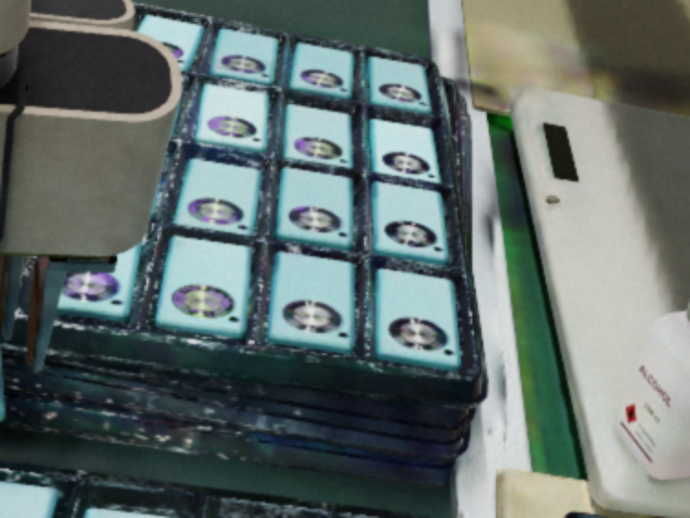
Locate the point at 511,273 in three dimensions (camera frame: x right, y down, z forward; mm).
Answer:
(142, 12, 1133)

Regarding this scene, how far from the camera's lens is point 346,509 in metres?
0.811

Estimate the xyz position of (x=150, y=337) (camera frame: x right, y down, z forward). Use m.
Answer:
(-0.114, 0.047, 0.813)

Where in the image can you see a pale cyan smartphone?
(209, 286)

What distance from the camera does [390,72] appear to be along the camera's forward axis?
124.9cm

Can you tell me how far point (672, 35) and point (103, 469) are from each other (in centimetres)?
112.1

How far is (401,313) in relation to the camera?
0.890 m

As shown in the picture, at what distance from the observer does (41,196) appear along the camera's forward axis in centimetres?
52.0

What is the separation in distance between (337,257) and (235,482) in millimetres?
182

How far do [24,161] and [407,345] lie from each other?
0.399 meters

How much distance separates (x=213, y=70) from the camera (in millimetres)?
1177

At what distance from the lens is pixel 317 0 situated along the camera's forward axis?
161.3 cm

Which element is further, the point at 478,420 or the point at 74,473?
the point at 478,420

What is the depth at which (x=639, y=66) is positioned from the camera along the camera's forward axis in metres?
1.576

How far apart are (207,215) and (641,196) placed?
0.429m

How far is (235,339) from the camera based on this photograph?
2.770ft
